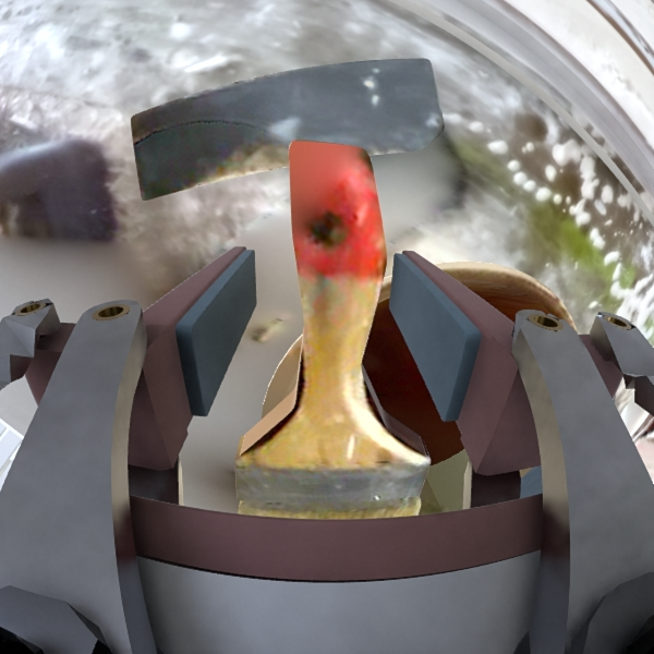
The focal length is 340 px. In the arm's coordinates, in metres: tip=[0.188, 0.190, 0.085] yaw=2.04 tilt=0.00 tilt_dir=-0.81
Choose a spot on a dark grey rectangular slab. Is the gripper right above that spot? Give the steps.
Dark grey rectangular slab: at (173, 154)
Where the gripper would land: (323, 269)
Gap right in the image: about -0.073 m
Gap up in the image: about 0.047 m
Image right, in the arm's axes = (cos(yaw), sin(yaw)) = (cos(2.04), sin(2.04)) = (-0.452, 0.892)
Image up, in the arm's axes = (-sin(yaw), cos(yaw)) = (-0.892, -0.452)
Move = gap right * image right + gap up * image up = -0.073 * (-0.452, 0.892) + 0.047 * (-0.892, -0.452) = (-0.009, -0.086) m
Goal = tip + move = (0.188, 0.190) + (-0.009, -0.086) = (0.179, 0.104) m
Distance to move = sqrt((-0.009)^2 + (-0.086)^2) = 0.086 m
Lined up (within 0.02 m)? 0.086 >= 0.02, so no
